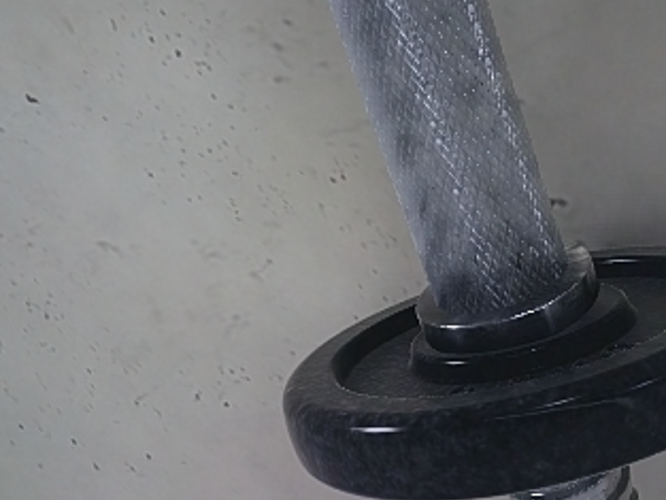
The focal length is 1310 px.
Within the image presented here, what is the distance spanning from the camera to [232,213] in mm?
329

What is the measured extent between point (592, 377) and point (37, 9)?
0.186 m

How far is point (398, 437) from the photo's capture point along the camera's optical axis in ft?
0.689

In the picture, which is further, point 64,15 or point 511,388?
point 64,15

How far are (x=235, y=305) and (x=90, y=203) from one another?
1.89 inches

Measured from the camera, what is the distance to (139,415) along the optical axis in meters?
0.381

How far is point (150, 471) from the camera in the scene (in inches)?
15.40

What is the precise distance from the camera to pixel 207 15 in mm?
304

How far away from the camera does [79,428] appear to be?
39.7 cm

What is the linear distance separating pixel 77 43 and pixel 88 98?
1.5 cm

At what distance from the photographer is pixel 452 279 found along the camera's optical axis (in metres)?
0.233

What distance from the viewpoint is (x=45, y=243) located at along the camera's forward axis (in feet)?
1.198

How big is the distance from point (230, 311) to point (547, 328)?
13.3cm

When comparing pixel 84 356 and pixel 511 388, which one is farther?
pixel 84 356

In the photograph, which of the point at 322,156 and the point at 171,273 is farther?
the point at 171,273

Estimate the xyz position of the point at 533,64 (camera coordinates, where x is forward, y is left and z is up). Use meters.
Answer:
(0.272, -0.042, 0.038)

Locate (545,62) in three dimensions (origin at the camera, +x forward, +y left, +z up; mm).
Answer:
(271, -44, 39)
